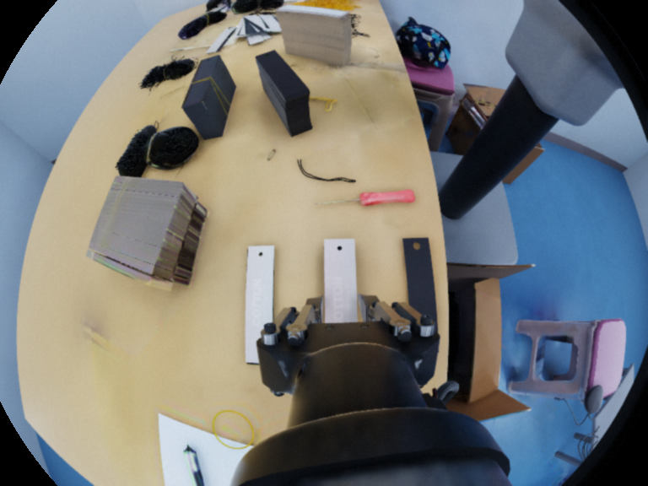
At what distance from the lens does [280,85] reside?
0.255 meters

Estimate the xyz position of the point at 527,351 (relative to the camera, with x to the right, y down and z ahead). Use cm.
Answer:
(99.3, 52.8, 84.1)

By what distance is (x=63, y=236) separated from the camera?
0.295 m

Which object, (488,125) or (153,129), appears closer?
(153,129)

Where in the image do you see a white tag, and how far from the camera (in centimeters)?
(337, 294), 22.6 centimeters

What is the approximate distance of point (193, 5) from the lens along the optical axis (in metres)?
0.603

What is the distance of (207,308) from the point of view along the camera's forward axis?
25.3 centimetres

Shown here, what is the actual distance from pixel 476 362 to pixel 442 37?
1107mm

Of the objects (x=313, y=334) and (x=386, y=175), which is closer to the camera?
(x=313, y=334)

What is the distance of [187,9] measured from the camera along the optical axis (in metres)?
0.603

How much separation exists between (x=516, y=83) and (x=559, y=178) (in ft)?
4.902

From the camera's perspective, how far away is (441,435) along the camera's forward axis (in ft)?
0.098

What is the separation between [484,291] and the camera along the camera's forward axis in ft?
1.947

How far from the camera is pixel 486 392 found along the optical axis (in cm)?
51.4

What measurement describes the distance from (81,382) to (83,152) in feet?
1.616

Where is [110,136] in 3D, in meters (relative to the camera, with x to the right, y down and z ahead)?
(-0.464, -0.231, 0.361)

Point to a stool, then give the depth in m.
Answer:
(582, 342), 0.484 m

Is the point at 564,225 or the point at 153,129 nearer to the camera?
the point at 153,129

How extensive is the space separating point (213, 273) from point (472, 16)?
4.350ft
